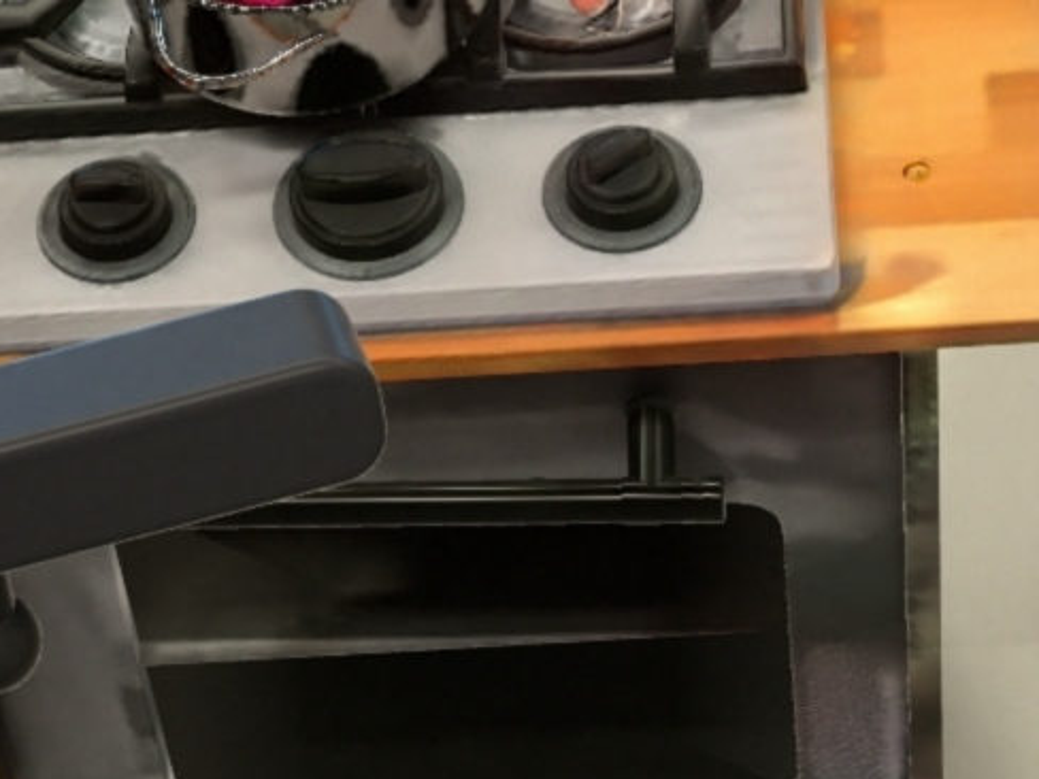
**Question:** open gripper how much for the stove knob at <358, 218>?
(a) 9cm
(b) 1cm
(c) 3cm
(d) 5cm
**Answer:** d

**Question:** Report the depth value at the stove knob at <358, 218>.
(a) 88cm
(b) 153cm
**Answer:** b

